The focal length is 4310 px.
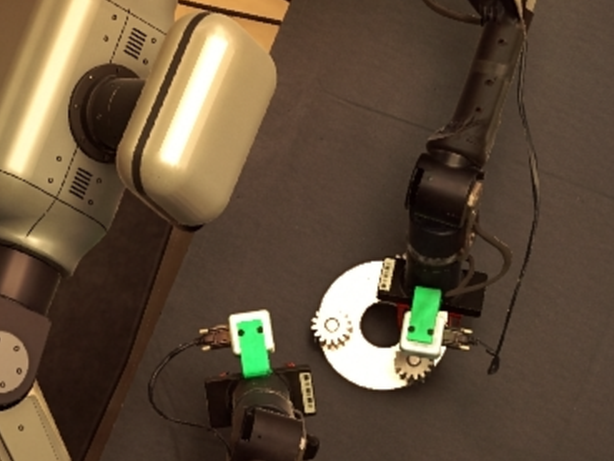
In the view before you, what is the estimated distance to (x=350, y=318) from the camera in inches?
176.09

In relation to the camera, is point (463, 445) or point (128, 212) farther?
point (128, 212)

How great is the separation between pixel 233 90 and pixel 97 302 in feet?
4.086

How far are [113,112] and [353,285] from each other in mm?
594

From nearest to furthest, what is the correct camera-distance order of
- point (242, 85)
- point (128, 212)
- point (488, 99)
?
point (242, 85)
point (488, 99)
point (128, 212)

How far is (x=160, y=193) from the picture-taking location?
388.1 cm

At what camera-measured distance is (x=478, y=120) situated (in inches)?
169.23

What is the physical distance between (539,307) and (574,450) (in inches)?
6.17

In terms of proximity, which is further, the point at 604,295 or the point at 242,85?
the point at 604,295

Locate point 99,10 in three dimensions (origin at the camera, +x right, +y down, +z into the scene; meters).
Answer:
(-0.195, -0.205, 4.036)

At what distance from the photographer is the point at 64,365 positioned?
5.102 m

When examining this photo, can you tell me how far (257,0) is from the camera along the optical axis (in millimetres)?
5542

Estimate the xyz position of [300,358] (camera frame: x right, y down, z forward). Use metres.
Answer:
(-0.007, 0.134, 4.498)

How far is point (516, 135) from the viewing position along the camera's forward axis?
4552mm

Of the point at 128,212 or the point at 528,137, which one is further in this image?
the point at 128,212

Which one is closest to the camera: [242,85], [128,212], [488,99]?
[242,85]

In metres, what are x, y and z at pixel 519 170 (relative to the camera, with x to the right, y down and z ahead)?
(0.224, -0.063, 4.542)

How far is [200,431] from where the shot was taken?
4481mm

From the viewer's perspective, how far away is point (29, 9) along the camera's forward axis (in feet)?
13.271

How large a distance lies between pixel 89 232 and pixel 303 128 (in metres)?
0.563

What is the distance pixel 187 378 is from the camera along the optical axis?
449.7cm

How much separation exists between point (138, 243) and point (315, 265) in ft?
2.134

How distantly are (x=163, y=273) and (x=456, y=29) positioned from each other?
73.6cm
